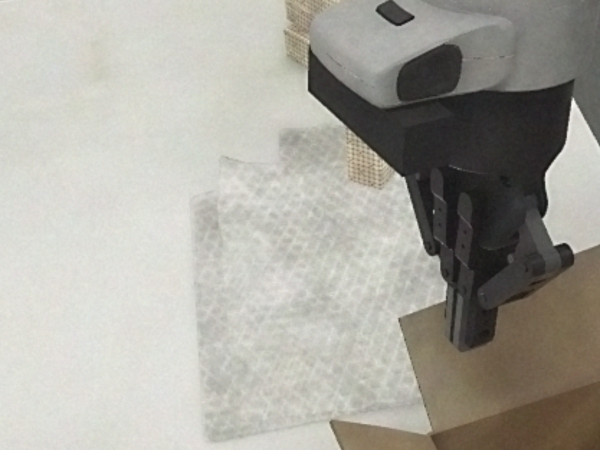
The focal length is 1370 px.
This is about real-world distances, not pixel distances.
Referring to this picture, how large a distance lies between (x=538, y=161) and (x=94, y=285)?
1.562 feet

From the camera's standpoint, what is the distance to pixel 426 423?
0.917 m

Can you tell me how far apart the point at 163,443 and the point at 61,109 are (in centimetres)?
38.9

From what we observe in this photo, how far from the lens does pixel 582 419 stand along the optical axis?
0.826 meters

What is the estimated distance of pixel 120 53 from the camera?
1252 mm

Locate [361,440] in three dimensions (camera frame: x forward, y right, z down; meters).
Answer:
(0.745, 0.033, 0.117)

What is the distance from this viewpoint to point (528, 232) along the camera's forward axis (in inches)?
25.96

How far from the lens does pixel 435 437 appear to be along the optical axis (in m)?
0.789

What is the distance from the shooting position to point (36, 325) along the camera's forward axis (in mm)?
1010

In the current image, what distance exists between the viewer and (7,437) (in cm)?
93.5

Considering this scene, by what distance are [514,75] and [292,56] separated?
0.620m

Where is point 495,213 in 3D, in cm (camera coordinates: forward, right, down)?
(67.0, 9.5, -0.6)

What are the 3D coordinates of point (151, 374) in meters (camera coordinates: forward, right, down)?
(0.967, -0.105, 0.106)

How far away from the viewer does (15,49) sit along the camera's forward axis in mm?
1270

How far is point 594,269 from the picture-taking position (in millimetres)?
811
